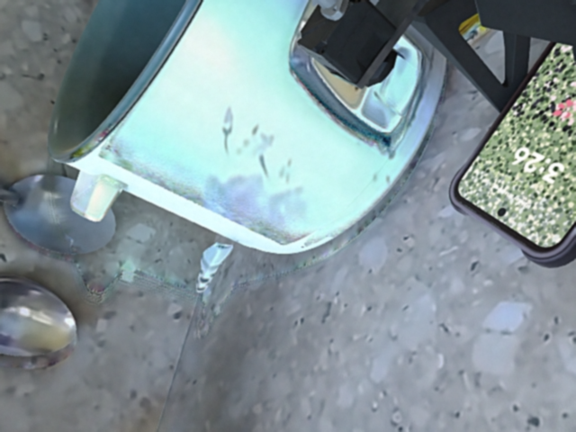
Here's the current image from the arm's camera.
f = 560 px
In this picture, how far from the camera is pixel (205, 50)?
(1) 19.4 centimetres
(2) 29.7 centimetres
(2) 29.7 centimetres
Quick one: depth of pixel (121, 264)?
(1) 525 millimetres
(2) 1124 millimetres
(1) 525 millimetres
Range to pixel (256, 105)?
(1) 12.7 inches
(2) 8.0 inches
(1) 12.7 inches
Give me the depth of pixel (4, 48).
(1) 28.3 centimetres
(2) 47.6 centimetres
(2) 47.6 centimetres
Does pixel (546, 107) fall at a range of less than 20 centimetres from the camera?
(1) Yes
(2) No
(2) No
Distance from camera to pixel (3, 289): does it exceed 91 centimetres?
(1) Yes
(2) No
(2) No
